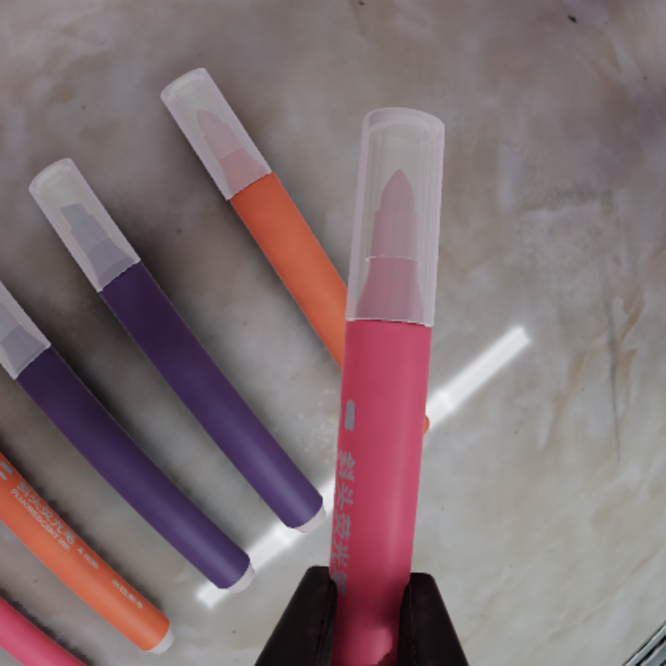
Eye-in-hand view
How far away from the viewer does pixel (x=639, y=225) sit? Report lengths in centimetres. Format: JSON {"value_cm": 19.6}
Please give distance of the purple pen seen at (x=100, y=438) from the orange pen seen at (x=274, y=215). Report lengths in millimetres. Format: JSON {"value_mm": 79}
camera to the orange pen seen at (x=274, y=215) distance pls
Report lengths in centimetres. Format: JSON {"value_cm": 14.4}
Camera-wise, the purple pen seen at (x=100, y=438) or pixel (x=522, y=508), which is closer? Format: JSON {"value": "purple pen seen at (x=100, y=438)"}
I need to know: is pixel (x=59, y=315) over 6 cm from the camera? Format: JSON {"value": true}
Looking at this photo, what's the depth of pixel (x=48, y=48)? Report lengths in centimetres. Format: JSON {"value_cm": 13.2}
